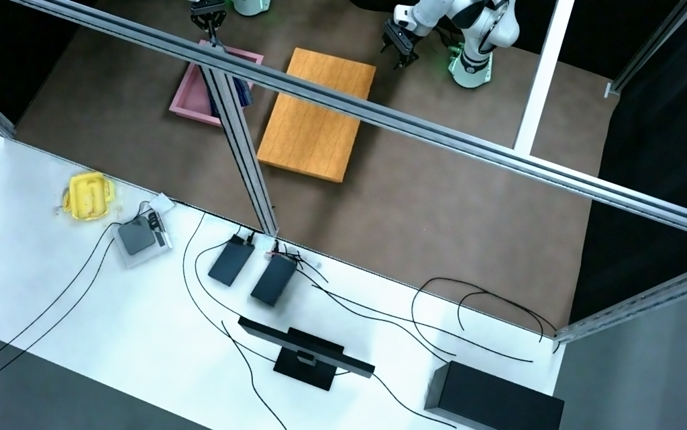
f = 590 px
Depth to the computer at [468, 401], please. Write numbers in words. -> Six feet.
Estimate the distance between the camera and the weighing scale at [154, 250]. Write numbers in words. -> Seven feet.
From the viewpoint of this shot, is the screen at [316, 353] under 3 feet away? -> No.
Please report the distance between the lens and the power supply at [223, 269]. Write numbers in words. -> Seven feet.
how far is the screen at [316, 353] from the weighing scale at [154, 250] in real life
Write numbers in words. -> Three feet.
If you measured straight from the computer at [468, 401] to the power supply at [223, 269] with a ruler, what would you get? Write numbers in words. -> Three feet.
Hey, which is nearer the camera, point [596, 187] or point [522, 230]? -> Point [596, 187].
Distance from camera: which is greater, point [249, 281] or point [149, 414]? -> Point [149, 414].
